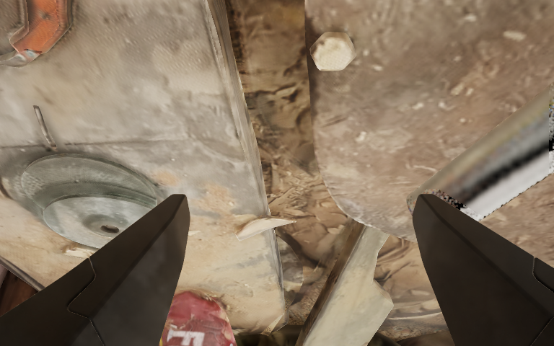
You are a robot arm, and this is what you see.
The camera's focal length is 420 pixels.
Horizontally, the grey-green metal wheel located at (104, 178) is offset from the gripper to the left.
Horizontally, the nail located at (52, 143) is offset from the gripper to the left.
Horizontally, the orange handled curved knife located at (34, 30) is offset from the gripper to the left.
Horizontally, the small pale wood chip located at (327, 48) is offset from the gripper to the right.
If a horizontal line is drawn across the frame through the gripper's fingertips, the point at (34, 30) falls above it.
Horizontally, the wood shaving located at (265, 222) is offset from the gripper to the left.
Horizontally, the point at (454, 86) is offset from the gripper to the right.
